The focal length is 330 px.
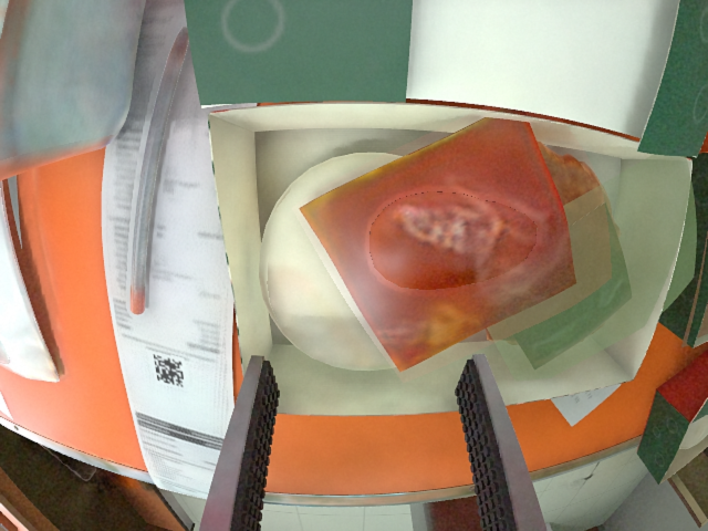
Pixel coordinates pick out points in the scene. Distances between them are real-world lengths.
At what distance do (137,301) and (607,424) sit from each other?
33.8 cm

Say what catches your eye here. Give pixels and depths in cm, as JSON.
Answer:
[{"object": "pen", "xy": [172, 69], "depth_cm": 10.7}, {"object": "red sauce sachet", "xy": [422, 290], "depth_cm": 10.0}]

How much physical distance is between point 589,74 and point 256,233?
0.131 meters

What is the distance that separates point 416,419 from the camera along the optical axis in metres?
0.181

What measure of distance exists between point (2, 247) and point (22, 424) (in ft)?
0.856

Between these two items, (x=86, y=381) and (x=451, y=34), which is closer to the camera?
(x=451, y=34)

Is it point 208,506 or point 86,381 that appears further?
point 86,381

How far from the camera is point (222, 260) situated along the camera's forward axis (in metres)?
0.144

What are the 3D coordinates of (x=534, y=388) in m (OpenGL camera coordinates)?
(0.077, -0.053, -0.122)

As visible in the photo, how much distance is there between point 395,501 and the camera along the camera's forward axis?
0.702 feet

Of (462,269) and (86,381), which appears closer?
(462,269)

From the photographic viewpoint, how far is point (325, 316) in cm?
11.4

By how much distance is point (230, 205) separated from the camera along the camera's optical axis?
10.0cm

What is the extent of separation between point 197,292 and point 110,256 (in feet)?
0.181

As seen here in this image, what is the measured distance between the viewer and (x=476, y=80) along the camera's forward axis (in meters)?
0.073

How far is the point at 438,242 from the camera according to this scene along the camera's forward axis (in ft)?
0.311

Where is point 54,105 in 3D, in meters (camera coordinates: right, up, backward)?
(-0.094, 0.050, -0.066)

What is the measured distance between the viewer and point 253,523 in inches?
2.80
